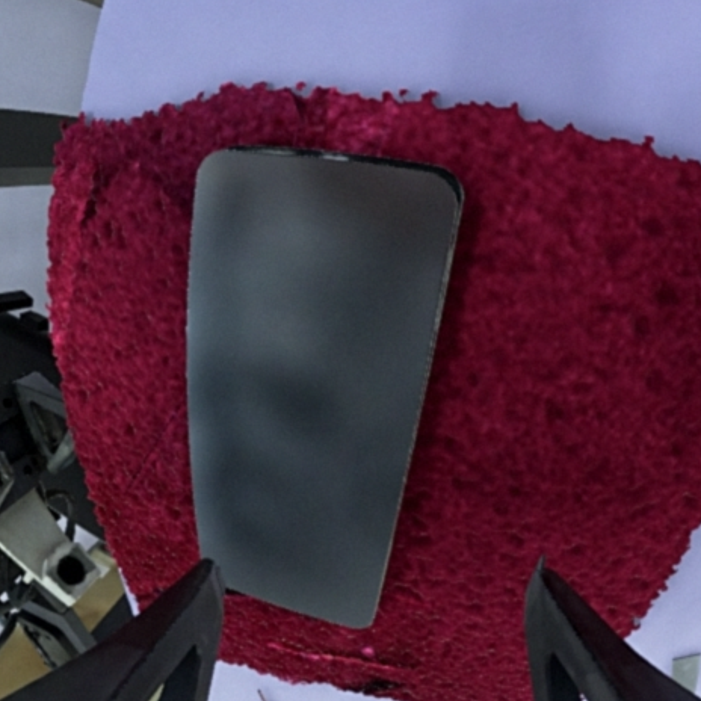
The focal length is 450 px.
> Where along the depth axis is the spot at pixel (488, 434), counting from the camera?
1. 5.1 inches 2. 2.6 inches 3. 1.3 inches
1.
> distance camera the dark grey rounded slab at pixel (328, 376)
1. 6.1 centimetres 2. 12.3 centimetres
2.
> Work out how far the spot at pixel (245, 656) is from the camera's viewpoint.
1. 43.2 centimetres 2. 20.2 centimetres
2.
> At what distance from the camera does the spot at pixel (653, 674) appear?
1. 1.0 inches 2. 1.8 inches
2.
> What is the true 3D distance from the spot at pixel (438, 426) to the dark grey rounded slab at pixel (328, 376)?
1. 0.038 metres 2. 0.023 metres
1.
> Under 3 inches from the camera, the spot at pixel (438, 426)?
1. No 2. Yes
1.
